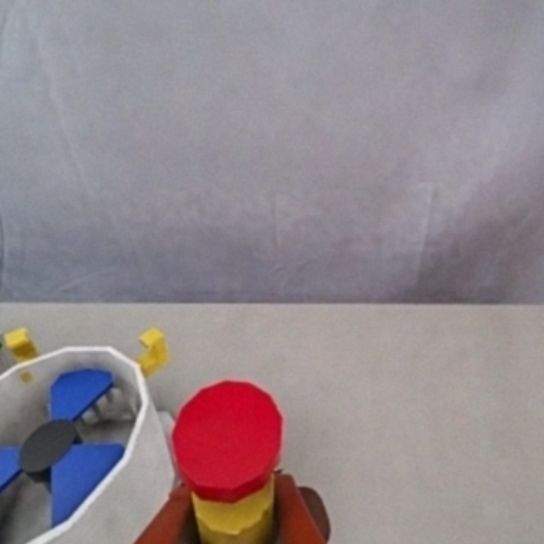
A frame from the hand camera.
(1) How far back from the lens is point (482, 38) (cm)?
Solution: Roughly 30.0 centimetres
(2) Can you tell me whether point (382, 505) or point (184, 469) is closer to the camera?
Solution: Point (184, 469)
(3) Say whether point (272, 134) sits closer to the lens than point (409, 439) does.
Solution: Nope
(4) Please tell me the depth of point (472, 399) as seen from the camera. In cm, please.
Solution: Roughly 31.4 centimetres
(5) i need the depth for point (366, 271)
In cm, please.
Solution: Roughly 47.8 centimetres
